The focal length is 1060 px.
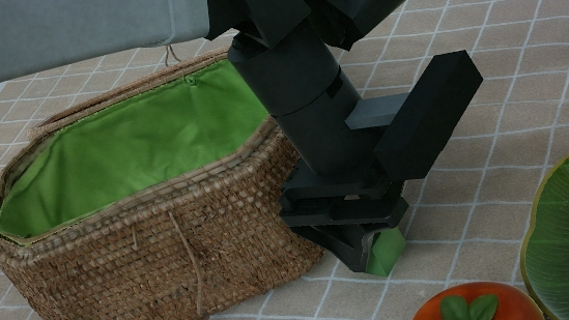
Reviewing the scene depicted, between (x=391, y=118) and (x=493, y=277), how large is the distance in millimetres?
160

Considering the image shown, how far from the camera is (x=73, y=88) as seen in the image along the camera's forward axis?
1222 millimetres

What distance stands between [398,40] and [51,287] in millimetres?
418

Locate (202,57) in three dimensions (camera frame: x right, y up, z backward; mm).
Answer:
(-83, 104, -1081)

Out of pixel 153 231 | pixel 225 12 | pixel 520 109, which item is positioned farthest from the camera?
pixel 520 109

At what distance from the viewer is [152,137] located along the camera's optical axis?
36.02 inches

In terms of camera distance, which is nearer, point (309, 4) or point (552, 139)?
point (309, 4)

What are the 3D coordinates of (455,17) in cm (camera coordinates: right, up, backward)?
(16.3, 13.6, -101.3)

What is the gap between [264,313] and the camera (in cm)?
81.7

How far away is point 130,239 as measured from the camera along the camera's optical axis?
78.4 cm

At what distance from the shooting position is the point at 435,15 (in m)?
1.030

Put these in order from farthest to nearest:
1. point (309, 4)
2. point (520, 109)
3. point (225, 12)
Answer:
point (520, 109), point (309, 4), point (225, 12)

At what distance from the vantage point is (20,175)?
89.0 centimetres

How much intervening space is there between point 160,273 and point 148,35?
0.255 meters

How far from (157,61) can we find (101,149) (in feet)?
0.953

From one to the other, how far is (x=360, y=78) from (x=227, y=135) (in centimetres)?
15.6

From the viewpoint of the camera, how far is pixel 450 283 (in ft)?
2.500

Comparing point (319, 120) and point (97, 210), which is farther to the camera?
point (97, 210)

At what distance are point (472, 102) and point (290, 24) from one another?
0.307 meters

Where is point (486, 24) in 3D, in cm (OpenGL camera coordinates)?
(18.7, 12.6, -98.4)

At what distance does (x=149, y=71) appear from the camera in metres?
1.178

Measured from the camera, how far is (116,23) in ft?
1.938

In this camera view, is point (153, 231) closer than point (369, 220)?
No
